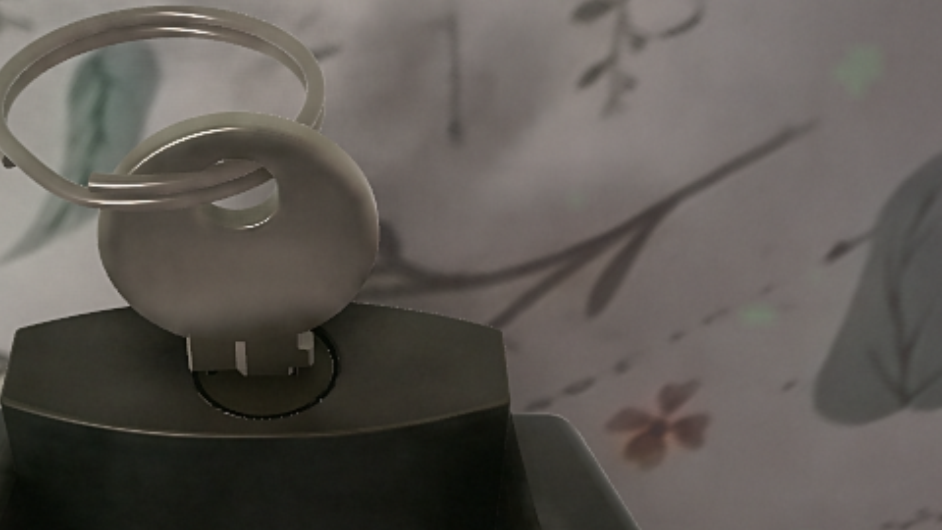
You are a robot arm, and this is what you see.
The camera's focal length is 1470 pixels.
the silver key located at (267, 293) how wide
Around 1.8 centimeters.

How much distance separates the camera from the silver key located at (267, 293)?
Around 8.9 centimeters.

